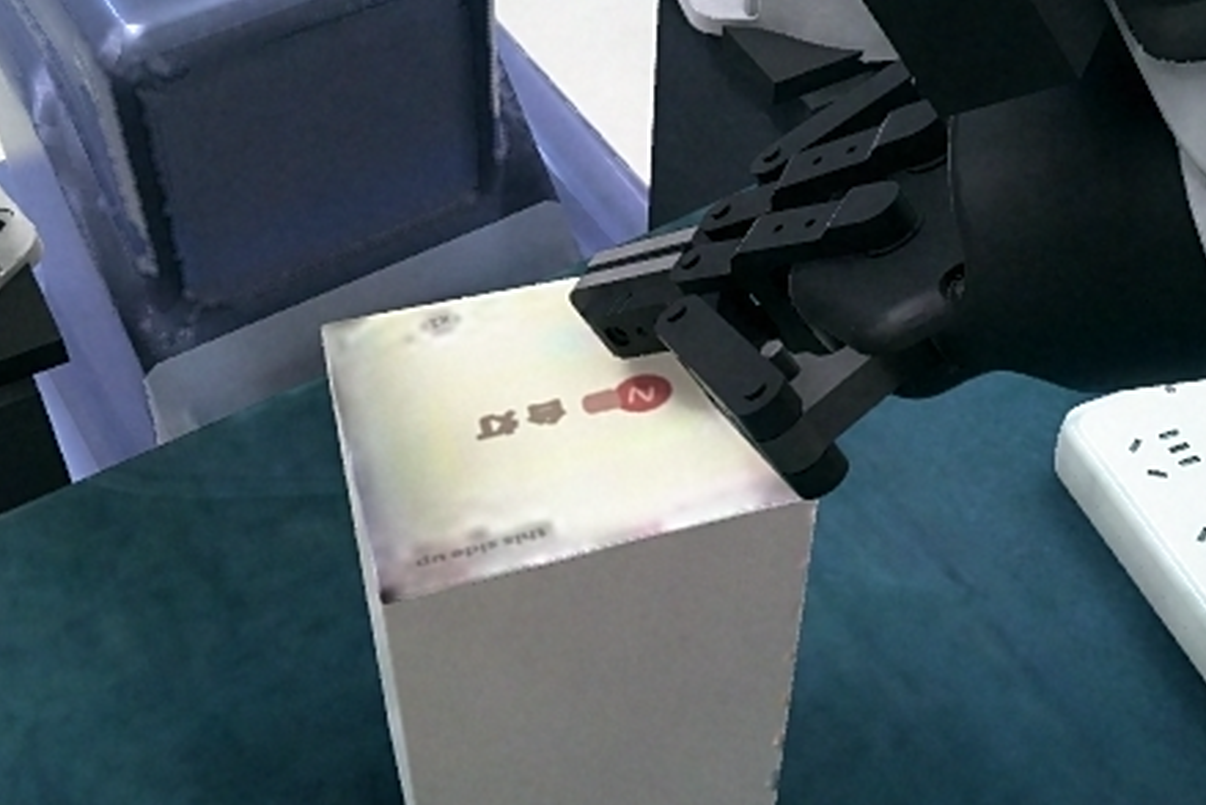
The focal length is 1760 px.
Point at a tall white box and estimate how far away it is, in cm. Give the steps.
Location: (504, 545)
Edge pixels: (376, 647), (807, 568)
Span in the image = √((807 - 376)² + (647 - 568)²) = 438 px
Physical span ≈ 10.7 cm
Depth = focal length · physical span / span in the image = 1760 · 10.7 / 438 = 43.0 cm
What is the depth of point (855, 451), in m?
0.67
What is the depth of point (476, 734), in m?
0.44
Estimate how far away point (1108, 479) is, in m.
0.63
